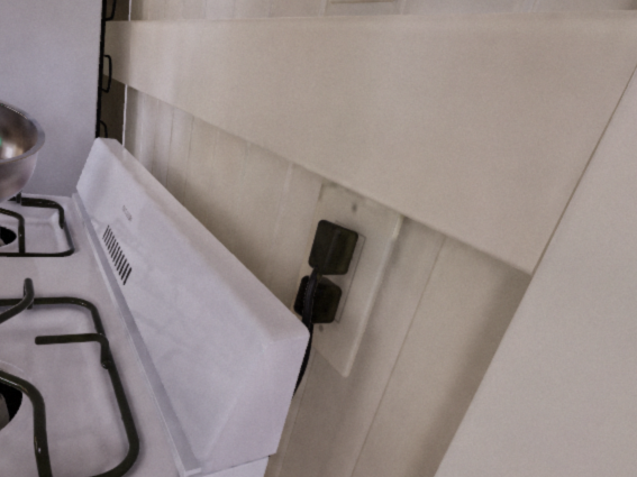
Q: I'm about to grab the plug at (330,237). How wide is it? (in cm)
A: 2.9cm
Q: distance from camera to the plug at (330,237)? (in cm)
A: 27.6cm
